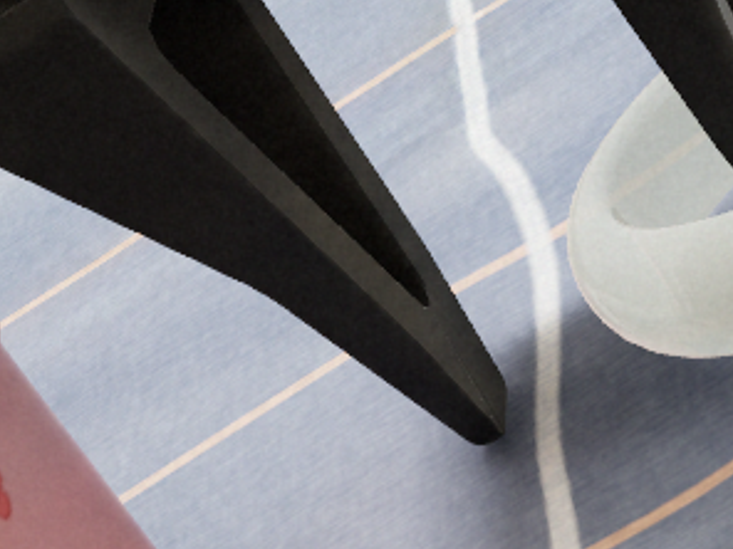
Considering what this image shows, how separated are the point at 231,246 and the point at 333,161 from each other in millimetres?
31

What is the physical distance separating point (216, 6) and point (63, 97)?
4.9 centimetres

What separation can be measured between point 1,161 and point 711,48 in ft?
0.232

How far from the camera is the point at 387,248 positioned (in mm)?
507

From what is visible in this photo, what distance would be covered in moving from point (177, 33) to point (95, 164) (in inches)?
1.73

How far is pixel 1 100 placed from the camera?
18.21 inches

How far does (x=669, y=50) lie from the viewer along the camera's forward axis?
47.6 centimetres

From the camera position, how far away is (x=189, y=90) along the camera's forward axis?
0.475 metres

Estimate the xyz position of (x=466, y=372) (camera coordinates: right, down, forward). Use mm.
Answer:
(10, 10, 502)

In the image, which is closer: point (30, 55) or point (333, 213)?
point (30, 55)

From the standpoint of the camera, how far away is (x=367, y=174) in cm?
51.2

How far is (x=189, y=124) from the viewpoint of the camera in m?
0.469

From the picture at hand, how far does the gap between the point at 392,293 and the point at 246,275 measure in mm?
19

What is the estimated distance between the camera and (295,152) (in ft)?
1.667

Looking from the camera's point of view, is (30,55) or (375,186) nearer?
(30,55)

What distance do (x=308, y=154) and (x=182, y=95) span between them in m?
0.038

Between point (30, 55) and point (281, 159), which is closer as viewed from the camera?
point (30, 55)

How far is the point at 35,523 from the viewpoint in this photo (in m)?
0.497

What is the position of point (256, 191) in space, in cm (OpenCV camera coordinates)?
(-1.1, -0.8, 47.5)

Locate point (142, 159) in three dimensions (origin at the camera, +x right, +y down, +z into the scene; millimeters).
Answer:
(-22, -11, 470)

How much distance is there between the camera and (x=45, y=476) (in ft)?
1.645
